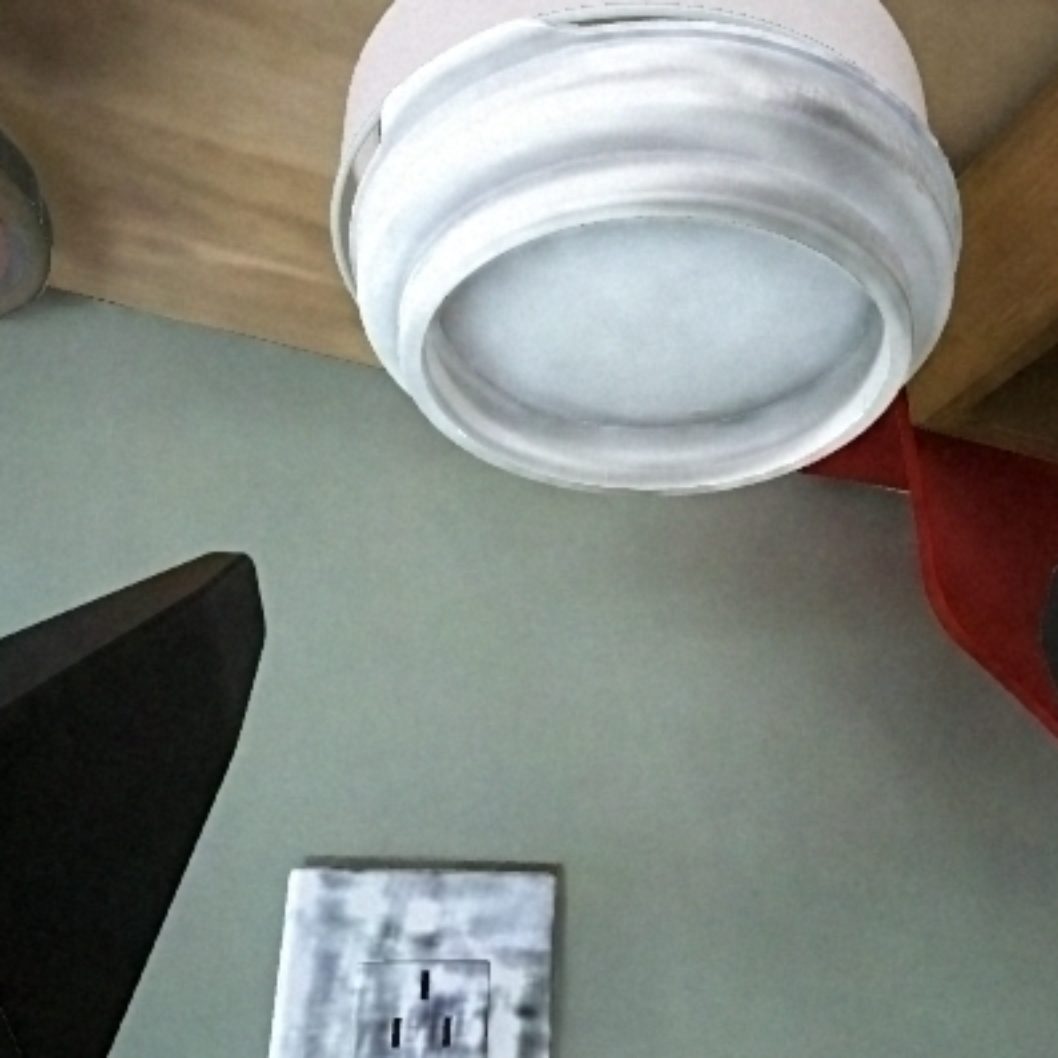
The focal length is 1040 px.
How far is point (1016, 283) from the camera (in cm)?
21.4
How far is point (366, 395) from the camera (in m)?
0.307
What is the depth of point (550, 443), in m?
0.191
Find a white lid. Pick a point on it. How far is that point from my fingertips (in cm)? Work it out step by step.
Where the fingertips would meet: at (657, 601), depth ≈ 11.4 cm
White lid: at (779, 262), depth ≈ 15.4 cm
Forward = object depth - fingertip depth = 15.4 - 11.4 = 4.0 cm
Right of the fingertips ≈ 1.9 cm
Down from the fingertips ≈ -5.2 cm
Straight-line distance = sqrt(forward^2 + right^2 + down^2) = sqrt(4.0^2 + 1.9^2 + (-5.2)^2) = 6.8 cm
